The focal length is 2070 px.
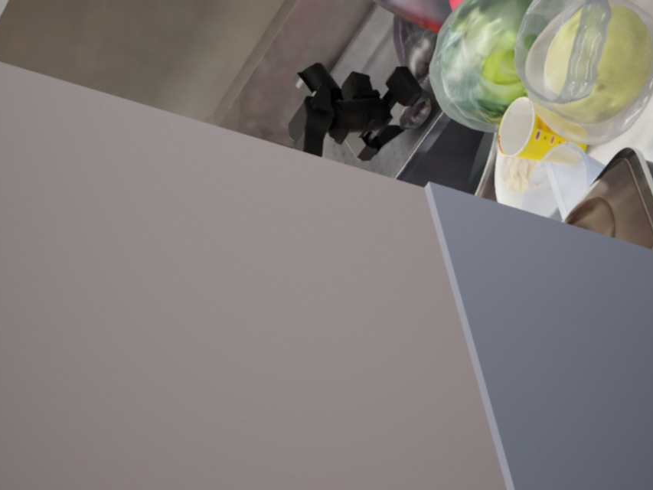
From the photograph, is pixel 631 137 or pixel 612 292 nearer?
pixel 612 292

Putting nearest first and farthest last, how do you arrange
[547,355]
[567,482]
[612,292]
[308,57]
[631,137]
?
1. [567,482]
2. [547,355]
3. [612,292]
4. [631,137]
5. [308,57]

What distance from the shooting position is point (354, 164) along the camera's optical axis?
3825 mm

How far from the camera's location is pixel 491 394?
1997 mm

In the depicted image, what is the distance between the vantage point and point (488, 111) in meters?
2.997

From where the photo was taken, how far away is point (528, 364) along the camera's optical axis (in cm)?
206.3

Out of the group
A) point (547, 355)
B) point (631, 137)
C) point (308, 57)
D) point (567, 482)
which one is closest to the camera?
point (567, 482)

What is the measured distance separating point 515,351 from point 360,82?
1547 millimetres

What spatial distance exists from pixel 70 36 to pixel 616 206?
5.192 feet

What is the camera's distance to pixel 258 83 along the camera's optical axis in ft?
12.884

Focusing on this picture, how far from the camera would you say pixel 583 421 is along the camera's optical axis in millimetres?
2042

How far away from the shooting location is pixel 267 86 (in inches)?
154.97

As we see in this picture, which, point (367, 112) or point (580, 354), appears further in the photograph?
point (367, 112)

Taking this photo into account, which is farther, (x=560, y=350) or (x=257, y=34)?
(x=257, y=34)

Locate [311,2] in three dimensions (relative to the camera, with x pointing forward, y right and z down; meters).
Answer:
(3.806, -0.027, -0.445)

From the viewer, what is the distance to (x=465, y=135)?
12.949ft

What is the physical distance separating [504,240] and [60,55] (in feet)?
6.026

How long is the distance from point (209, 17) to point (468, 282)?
1.843m

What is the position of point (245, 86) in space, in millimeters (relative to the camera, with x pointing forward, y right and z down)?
(3928, -154, -301)

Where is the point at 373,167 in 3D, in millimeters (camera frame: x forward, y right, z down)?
(3756, 85, -141)

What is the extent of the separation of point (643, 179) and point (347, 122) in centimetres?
104.4

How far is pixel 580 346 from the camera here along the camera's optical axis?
2.130m

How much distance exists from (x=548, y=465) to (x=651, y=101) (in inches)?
38.77
